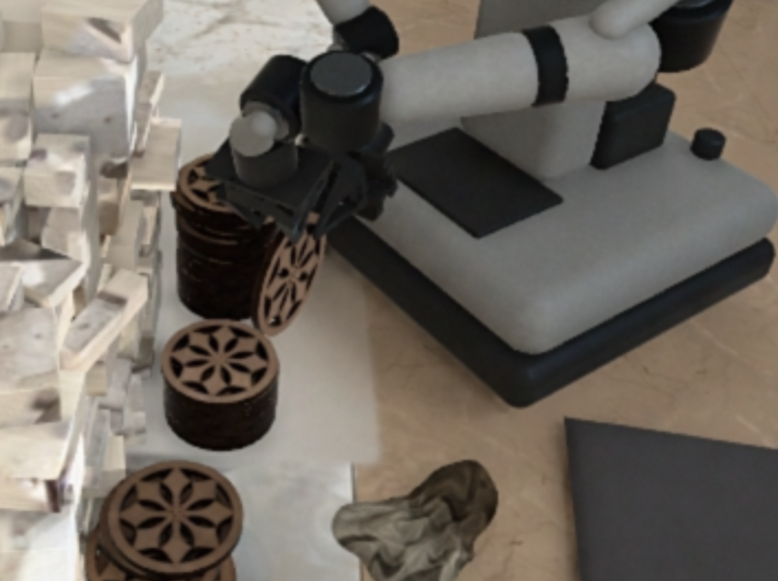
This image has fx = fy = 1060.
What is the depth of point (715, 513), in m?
1.136
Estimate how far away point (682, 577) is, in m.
1.068
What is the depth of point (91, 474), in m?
1.081
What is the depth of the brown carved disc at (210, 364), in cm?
122.3
